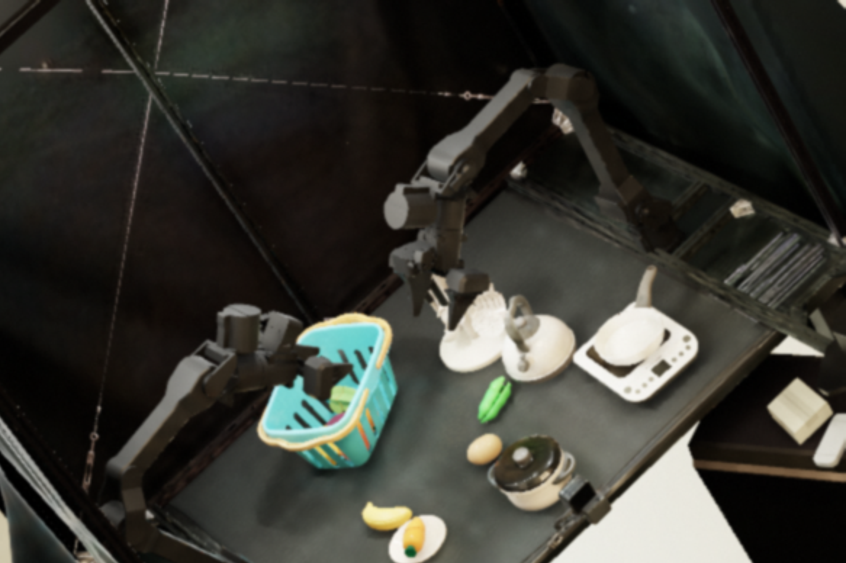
Input: the pot lid at x=520, y=473, width
Output: 0.12 m, roughly.
Input: Quick check: how far is the pan at x=642, y=338 from the teal basket at x=369, y=393?
Output: Around 0.46 m, point to point.
